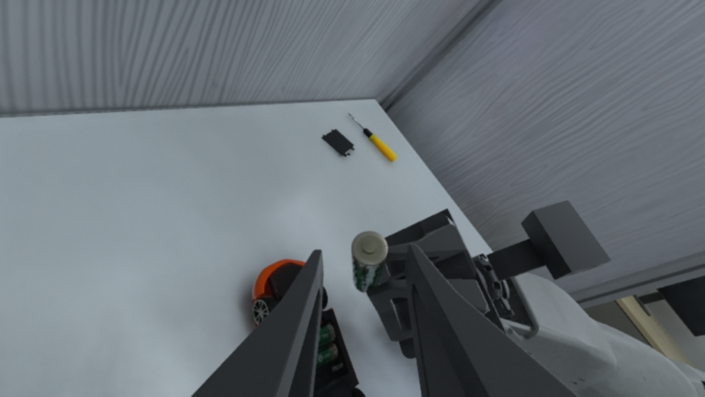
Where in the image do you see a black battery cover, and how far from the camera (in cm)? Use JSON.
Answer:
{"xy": [341, 141], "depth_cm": 52.5}

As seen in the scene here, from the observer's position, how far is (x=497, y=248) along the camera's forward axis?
0.786 meters

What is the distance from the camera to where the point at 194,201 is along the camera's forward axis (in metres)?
0.287

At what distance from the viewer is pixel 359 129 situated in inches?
24.02

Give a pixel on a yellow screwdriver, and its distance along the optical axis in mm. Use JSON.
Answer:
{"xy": [371, 137], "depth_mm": 600}

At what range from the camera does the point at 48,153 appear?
0.229 metres

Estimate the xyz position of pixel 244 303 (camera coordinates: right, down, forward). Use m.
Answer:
(-0.099, 0.097, 0.266)

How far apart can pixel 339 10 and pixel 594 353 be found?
491 millimetres

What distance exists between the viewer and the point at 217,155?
335mm

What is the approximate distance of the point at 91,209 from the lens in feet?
0.749

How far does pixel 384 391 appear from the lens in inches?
12.27

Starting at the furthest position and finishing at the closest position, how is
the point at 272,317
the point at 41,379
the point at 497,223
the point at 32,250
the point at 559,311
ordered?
1. the point at 497,223
2. the point at 559,311
3. the point at 32,250
4. the point at 41,379
5. the point at 272,317

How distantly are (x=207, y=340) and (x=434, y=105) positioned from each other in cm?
72.5

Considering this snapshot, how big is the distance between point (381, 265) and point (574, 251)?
0.453 ft

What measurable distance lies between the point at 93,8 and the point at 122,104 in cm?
9.7

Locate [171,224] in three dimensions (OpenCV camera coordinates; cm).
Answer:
(-16.4, 2.4, 26.1)

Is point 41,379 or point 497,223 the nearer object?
point 41,379

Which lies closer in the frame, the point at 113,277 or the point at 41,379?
the point at 41,379

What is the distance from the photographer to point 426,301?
90 mm
